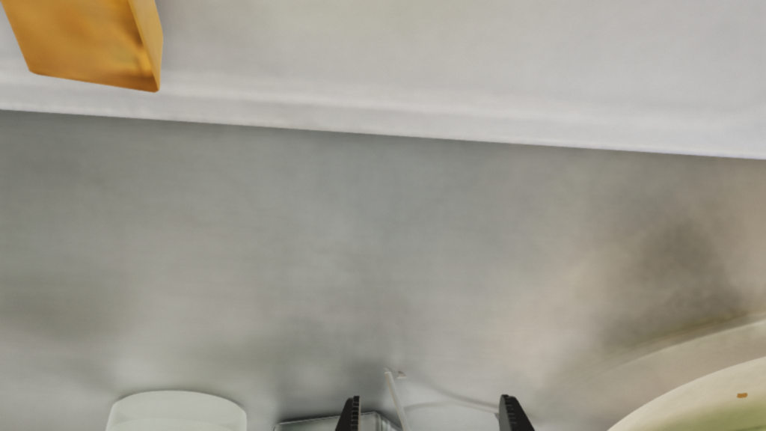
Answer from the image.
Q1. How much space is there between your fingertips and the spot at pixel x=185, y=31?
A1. 0.076 meters

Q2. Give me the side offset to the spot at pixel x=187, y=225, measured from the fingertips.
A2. 0.061 meters left

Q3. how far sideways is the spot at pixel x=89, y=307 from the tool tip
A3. 0.106 meters left

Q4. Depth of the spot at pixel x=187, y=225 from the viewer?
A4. 0.194 meters

